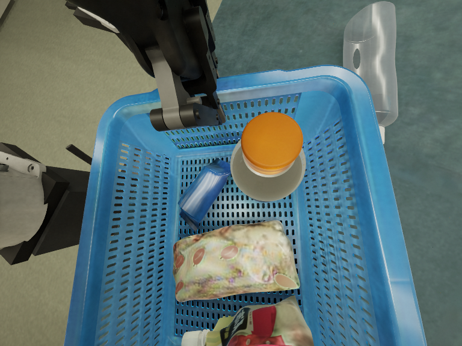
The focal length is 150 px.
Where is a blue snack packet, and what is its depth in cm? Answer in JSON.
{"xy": [203, 199], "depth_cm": 20.2}
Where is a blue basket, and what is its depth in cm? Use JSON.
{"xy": [389, 275], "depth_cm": 10.0}
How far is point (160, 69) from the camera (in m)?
0.073
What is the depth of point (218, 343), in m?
0.157
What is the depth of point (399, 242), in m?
0.103
